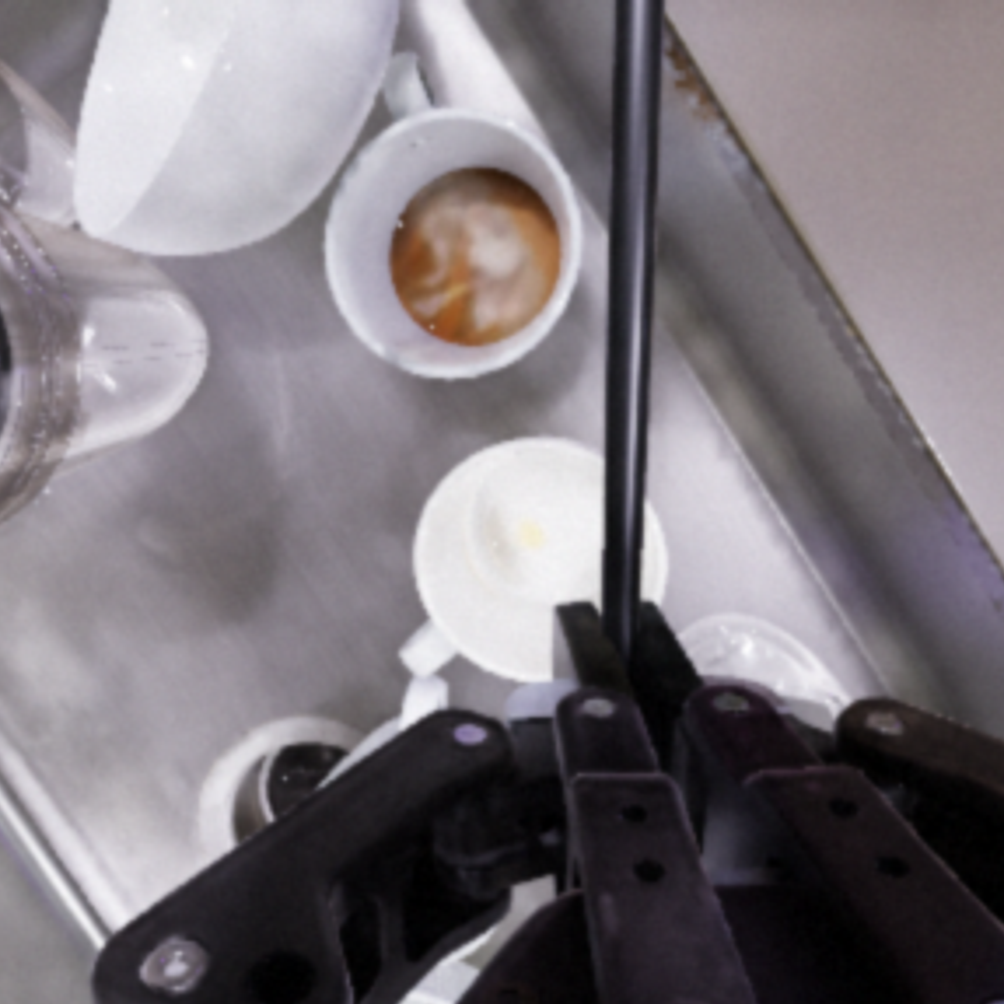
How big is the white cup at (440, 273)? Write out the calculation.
Actual span ≈ 9.0 cm
Endpoints: (402, 369), (505, 115)
Span in the image = √((505 - 402)² + (369 - 115)²) = 274 px
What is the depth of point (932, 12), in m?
0.174
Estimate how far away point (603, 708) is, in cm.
12.2
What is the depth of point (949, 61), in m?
0.175
